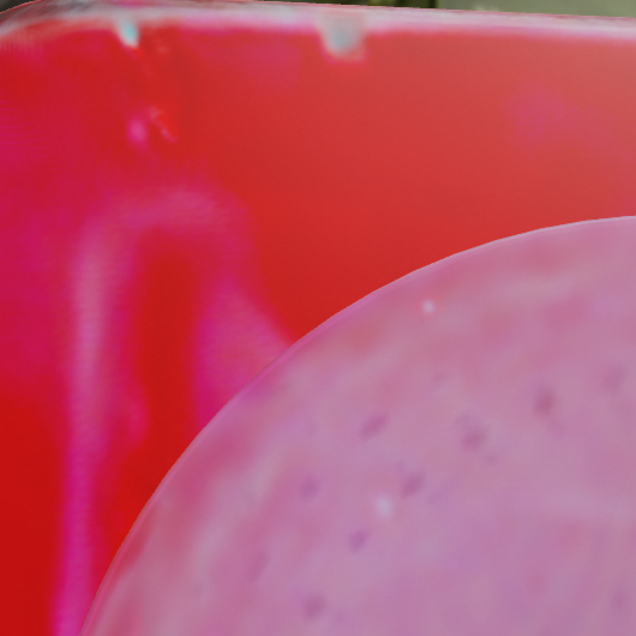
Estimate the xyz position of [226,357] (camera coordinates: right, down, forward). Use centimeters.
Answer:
(-1.3, 0.5, 19.1)

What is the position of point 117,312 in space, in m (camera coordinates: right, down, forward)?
(-0.028, -0.001, 0.194)

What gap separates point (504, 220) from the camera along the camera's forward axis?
193 millimetres

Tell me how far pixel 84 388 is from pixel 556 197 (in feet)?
0.232

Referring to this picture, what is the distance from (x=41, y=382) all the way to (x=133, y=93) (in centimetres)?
4.3

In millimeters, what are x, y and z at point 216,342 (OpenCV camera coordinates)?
(-14, 3, 192)

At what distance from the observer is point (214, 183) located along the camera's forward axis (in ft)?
0.645

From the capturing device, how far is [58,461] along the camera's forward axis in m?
0.190

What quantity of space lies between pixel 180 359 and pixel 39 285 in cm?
2.3

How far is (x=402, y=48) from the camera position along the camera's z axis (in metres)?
0.199

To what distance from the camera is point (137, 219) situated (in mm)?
196

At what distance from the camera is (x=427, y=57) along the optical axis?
19.9cm

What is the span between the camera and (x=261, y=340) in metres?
0.192

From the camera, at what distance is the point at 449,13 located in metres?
0.201

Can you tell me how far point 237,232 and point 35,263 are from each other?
1.12 inches

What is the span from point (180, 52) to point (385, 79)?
0.098 feet

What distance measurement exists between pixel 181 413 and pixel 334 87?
0.051 metres

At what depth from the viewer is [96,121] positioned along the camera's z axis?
0.654ft
